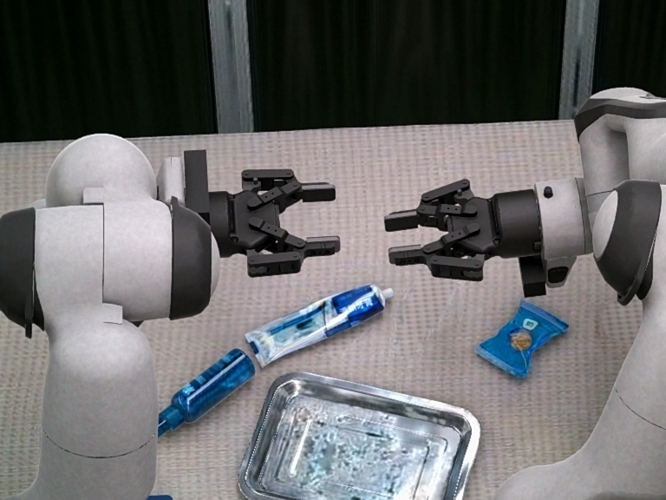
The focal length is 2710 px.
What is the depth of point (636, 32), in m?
3.85
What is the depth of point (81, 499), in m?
2.54
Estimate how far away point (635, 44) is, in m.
3.87
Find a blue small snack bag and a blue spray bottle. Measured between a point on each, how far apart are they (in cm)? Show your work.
Blue small snack bag: at (511, 358), depth ≈ 322.7 cm
Blue spray bottle: at (189, 407), depth ≈ 316.8 cm
Difference across the image ≈ 38.4 cm
Depth difference = 322.7 - 316.8 = 5.9 cm
Straight-line distance = √(difference across the image² + depth difference²) = √(38.4² + 5.9²) = 38.9 cm
